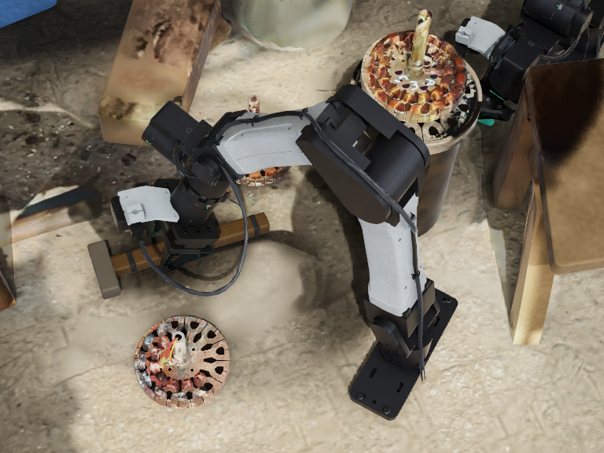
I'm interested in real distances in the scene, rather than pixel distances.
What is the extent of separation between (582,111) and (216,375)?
58.0 cm

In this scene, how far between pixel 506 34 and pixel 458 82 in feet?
0.768

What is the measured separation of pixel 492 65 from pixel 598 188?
288mm

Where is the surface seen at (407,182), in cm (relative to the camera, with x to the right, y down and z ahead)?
(11.2, -4.7, 117.9)

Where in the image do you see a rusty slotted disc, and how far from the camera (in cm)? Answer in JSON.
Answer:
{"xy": [183, 368], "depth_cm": 147.4}

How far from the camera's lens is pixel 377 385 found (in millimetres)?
1460

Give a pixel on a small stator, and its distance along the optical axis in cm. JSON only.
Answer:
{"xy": [432, 83], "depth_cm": 137.9}

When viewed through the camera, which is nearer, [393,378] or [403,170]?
[403,170]

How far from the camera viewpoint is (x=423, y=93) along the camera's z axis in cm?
136.4

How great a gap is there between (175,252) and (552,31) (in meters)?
0.587

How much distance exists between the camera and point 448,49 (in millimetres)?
1399

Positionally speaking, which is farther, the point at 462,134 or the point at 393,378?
the point at 393,378

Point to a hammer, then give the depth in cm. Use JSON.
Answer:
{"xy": [109, 282], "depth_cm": 152.2}

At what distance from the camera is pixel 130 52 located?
1662mm

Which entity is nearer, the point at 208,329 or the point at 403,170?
the point at 403,170

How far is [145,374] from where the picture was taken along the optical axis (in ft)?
4.792

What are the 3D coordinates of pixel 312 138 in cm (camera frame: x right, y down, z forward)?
(1.1, -9.2, 114.9)

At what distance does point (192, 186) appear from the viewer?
1426 millimetres

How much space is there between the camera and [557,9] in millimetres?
1454

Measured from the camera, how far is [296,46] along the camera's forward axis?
1747 mm
